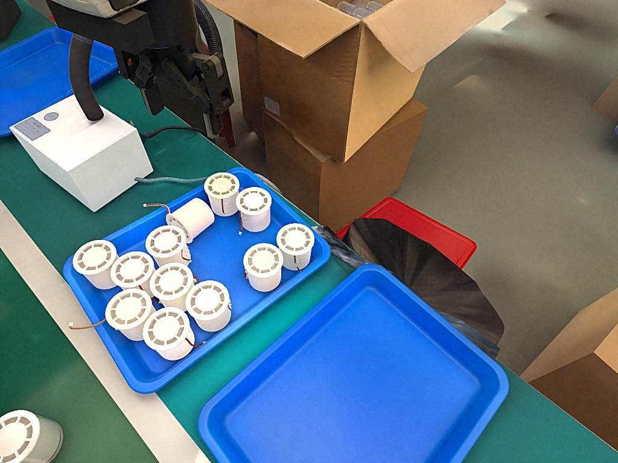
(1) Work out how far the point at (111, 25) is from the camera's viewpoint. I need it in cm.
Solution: 30.8 cm
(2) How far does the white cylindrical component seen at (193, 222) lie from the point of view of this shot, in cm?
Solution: 58.4 cm
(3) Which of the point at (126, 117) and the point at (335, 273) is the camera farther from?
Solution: the point at (126, 117)
